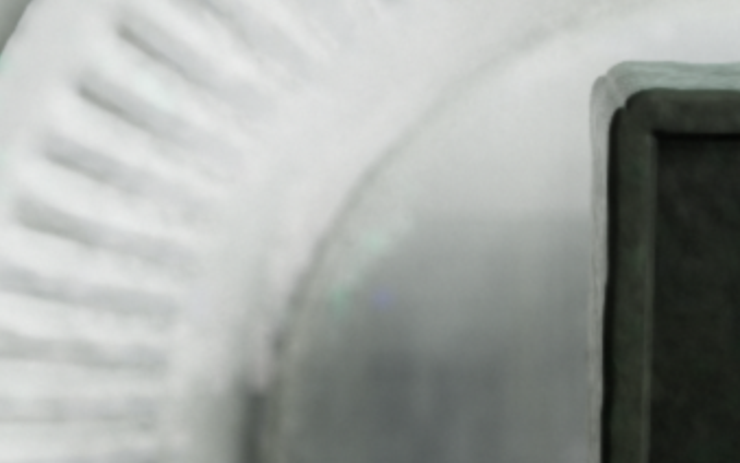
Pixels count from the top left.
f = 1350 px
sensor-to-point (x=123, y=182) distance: 0.18 m
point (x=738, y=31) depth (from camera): 0.18 m
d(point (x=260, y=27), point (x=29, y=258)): 0.04 m
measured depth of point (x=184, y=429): 0.19 m
